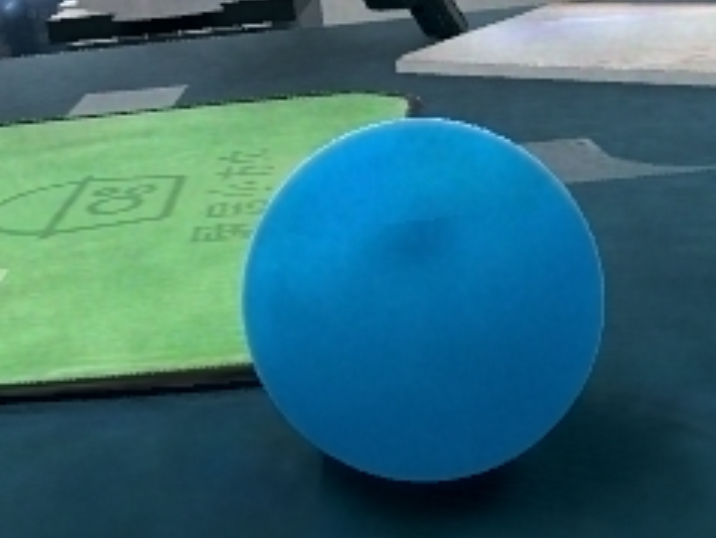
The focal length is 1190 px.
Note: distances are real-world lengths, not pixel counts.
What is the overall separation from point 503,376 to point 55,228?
226 millimetres

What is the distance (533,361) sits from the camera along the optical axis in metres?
0.19

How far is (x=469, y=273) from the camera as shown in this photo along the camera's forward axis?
0.598 feet

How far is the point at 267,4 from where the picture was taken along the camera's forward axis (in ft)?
2.55

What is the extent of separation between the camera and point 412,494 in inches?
8.37

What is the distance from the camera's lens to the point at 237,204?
38.0 centimetres

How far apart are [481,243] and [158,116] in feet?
1.17

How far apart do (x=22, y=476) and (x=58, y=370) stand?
0.139ft

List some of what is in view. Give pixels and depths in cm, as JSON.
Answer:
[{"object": "blue ball", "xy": [433, 285], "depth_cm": 18.1}, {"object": "white notebook", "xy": [654, 58], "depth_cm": 50.7}]

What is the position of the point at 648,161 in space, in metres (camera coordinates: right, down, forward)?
(0.094, -0.035, 0.387)

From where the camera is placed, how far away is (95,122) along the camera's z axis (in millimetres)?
521

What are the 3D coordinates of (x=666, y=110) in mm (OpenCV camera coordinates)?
(115, -60, 447)

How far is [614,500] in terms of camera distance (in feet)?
0.67

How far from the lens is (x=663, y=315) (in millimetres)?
273
